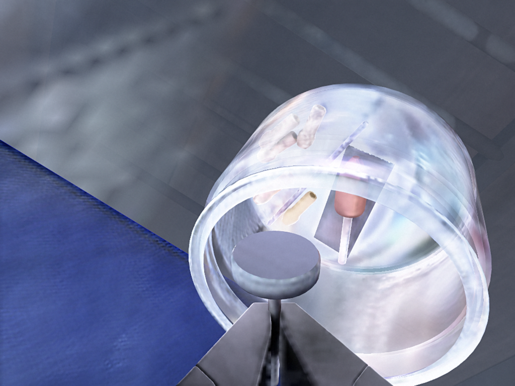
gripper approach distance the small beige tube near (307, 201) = 4.2 cm
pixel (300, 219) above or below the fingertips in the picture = Above
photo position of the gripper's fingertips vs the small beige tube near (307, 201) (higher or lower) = Lower
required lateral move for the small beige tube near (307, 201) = Right
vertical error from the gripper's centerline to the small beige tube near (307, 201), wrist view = Up: 2.0 cm
